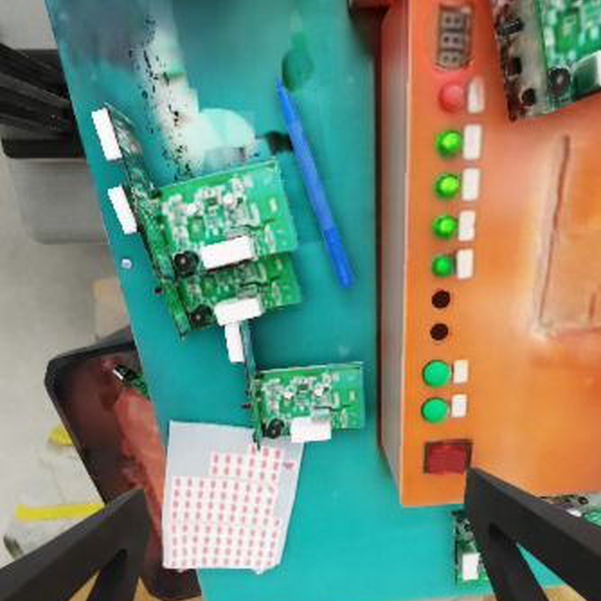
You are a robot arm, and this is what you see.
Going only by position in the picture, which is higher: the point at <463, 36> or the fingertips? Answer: the point at <463, 36>
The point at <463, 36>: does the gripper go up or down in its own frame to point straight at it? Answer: up
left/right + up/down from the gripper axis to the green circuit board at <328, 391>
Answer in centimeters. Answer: right: 2.1cm; down: 6.4cm
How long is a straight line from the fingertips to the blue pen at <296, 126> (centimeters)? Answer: 22.1cm
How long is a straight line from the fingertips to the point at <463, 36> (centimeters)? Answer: 20.5cm
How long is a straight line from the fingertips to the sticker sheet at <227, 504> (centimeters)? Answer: 27.2cm
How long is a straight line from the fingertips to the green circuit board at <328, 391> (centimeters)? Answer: 19.5cm
